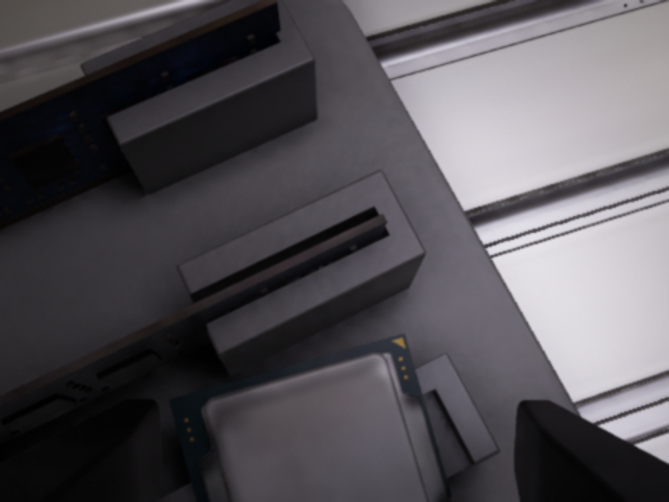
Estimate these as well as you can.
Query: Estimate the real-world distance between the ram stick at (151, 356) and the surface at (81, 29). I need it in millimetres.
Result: 77 mm
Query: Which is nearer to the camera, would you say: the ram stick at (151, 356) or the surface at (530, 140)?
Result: The ram stick at (151, 356)
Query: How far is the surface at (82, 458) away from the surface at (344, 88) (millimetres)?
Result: 92 mm
